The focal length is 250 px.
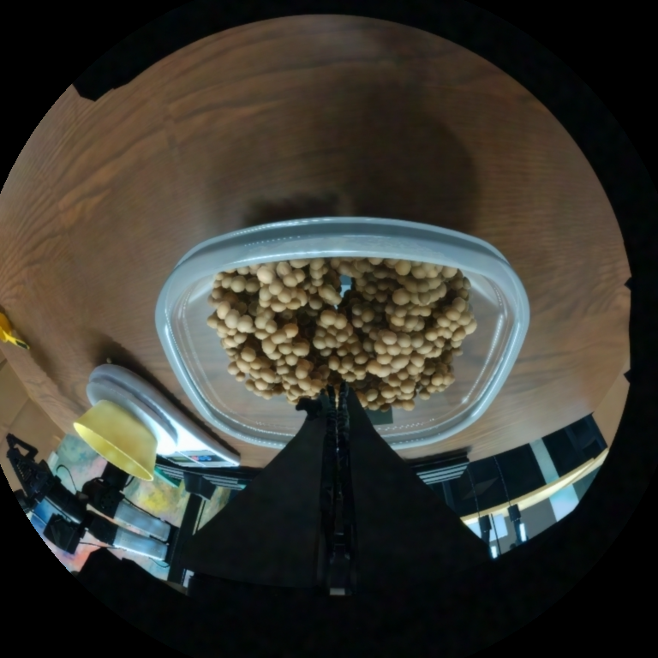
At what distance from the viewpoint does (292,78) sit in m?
0.082

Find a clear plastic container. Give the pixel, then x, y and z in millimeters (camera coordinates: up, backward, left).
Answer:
(505, 335), at (-3, -88, -77)

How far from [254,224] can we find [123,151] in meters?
0.122

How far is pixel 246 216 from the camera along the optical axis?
0.130 m

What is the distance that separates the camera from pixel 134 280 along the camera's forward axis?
6.02 inches

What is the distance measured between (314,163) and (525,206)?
5.58 inches

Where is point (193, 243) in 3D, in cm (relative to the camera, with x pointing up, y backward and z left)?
(5.7, -13.9, 9.0)

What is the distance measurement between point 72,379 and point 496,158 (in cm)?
59.9

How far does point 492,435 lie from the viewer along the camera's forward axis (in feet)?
0.885

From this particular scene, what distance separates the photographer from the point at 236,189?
12.1 cm

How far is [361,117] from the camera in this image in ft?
0.317

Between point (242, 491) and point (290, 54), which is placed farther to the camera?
point (290, 54)

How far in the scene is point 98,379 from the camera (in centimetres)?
18.2

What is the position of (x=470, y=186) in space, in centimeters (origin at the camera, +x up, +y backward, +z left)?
(8.6, -11.3, -8.6)

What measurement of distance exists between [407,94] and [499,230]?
103 millimetres

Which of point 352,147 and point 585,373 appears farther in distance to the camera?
point 585,373

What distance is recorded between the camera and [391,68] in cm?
7.6

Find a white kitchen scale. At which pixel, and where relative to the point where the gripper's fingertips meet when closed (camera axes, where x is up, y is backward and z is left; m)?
(167, 427), offset (-0.081, -0.119, 0.184)

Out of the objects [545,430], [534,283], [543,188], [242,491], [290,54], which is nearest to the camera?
[242,491]
